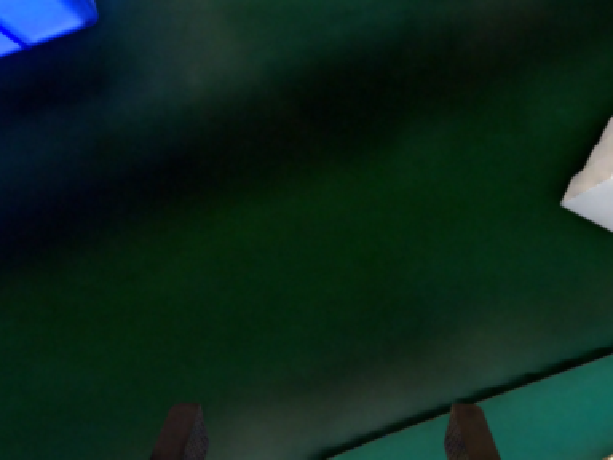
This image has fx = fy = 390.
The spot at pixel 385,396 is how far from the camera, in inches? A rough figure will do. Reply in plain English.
It's 9 inches away.
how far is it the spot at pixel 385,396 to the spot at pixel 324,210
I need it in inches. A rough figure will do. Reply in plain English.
I get 5 inches.
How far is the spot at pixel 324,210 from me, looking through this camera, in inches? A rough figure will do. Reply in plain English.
It's about 10 inches away.
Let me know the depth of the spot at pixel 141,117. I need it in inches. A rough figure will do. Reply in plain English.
Approximately 11 inches.
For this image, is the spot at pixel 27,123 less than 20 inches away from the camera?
yep
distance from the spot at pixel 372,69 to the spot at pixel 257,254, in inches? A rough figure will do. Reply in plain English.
About 6 inches, straight-line.
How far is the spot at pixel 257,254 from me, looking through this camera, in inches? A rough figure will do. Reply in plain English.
Approximately 10 inches.
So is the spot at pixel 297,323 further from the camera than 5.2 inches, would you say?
yep
